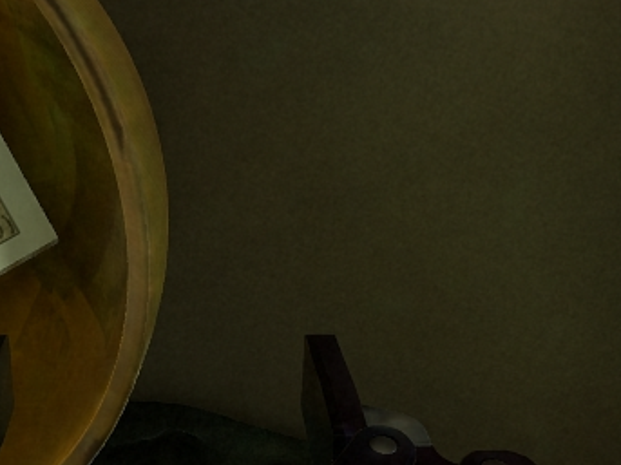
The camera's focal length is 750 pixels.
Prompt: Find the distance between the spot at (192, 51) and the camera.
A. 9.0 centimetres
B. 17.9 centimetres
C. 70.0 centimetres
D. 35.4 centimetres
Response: D

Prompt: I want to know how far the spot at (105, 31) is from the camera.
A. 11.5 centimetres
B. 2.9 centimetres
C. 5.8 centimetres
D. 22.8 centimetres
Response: D

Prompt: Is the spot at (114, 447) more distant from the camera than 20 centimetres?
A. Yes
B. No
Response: A

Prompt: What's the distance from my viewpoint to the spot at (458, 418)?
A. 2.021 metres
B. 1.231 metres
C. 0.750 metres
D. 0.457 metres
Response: D

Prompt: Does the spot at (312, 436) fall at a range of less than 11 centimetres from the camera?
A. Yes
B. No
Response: B

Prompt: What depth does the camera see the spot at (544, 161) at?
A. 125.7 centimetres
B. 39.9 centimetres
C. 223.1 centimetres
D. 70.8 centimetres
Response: B

